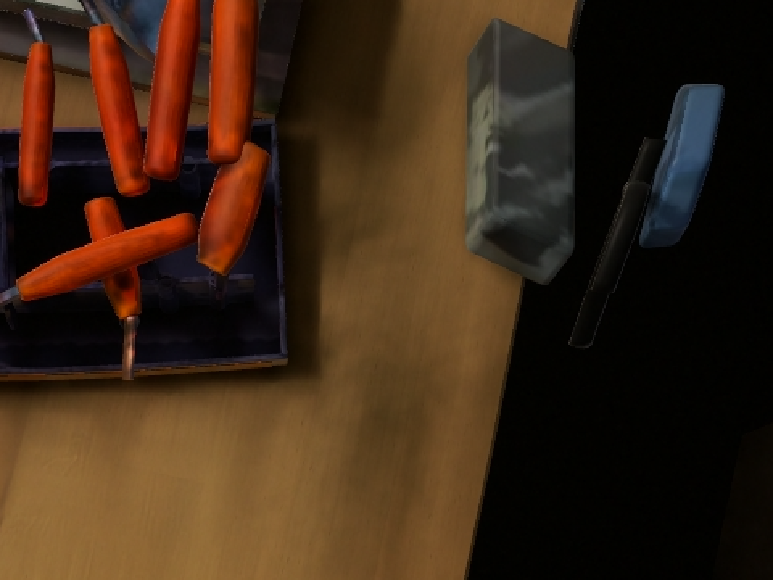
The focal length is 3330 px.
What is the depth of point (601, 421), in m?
2.721
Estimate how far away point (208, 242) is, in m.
1.546
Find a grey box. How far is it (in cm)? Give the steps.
Position in the image: (506, 99)
Edge pixels: (520, 27), (520, 273)
Size in the image = 273 − 27 = 246 px
Real size ≈ 13.1 cm
Distance from the camera = focal length × real size ÷ size in the image = 3330 × 13.1 ÷ 246 = 177.3 cm
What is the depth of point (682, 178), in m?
1.743
